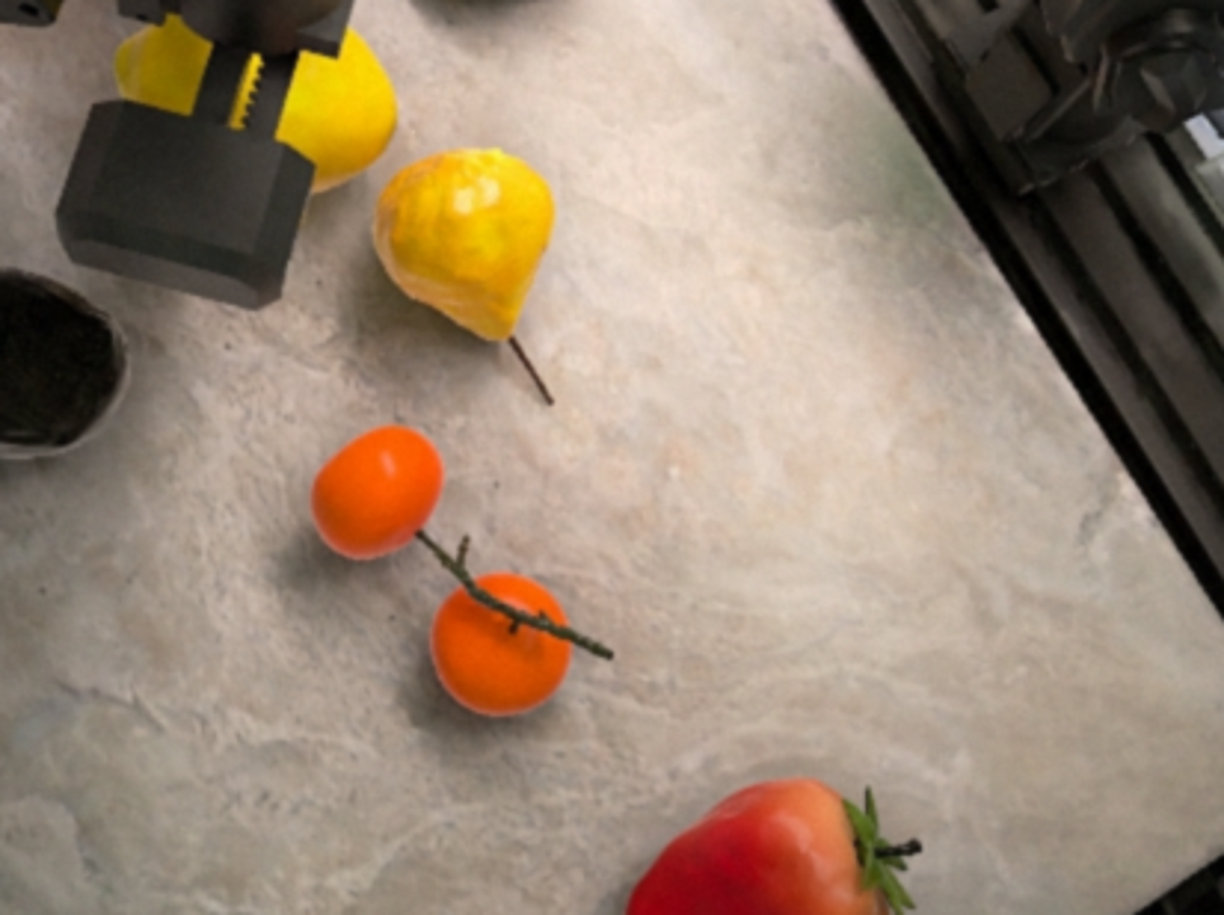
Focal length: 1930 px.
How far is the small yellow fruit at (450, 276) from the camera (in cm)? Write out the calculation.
True size ≈ 4.6 cm
Endpoints: (391, 276), (535, 276)
Size in pixels = 535 − 391 = 144 px
Distance from the camera = focal length × true size / size in pixels = 1930 × 4.6 / 144 = 61.7 cm
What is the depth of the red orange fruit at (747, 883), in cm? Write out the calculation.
True size ≈ 7.7 cm
Endpoints: (637, 883), (900, 883)
Size in pixels = 900 − 637 = 263 px
Distance from the camera = focal length × true size / size in pixels = 1930 × 7.7 / 263 = 56.5 cm
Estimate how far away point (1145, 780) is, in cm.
62.9
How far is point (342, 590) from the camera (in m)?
0.601
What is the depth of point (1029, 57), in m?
0.645
